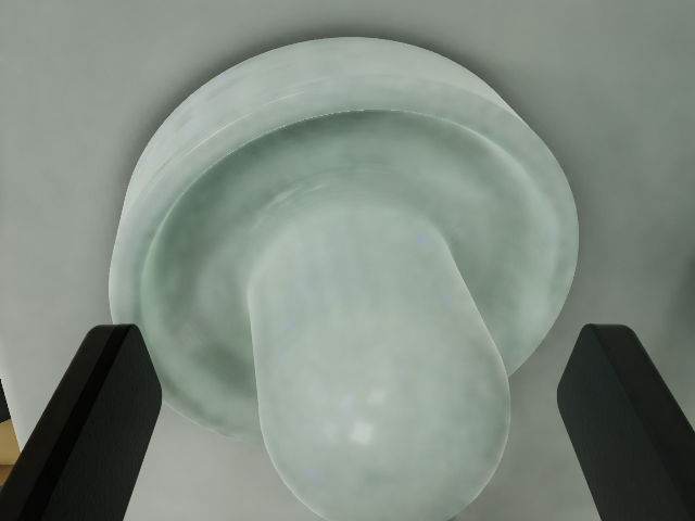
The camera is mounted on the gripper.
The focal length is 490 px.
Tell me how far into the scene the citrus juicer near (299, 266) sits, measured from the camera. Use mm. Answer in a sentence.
The citrus juicer near (299, 266) sits about 87 mm away.
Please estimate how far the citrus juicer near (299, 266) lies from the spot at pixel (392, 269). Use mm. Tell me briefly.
Looks like 17 mm.
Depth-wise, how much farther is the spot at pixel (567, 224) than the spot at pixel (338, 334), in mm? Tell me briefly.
27 mm, approximately.
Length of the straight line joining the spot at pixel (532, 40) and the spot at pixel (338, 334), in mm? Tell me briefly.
Around 74 mm, point to point.
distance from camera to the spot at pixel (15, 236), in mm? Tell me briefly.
107 mm from the camera.
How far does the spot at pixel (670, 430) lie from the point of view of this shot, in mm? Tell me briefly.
Roughly 64 mm from the viewpoint.
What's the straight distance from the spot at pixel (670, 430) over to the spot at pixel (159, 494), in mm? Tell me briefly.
About 163 mm, straight-line.
